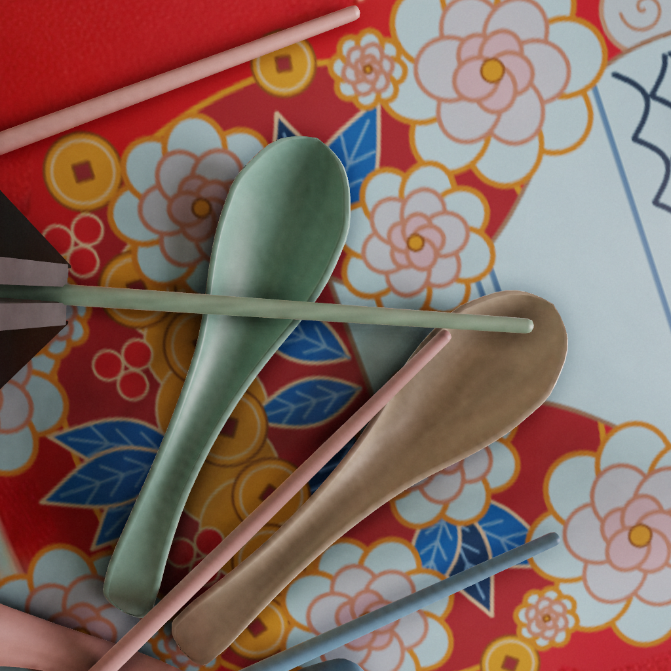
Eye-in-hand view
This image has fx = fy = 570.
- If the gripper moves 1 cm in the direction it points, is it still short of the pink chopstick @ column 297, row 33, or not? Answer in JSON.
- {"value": true}
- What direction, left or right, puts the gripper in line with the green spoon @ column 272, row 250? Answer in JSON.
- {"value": "right"}
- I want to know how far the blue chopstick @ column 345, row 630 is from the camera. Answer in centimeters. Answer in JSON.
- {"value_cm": 16.5}
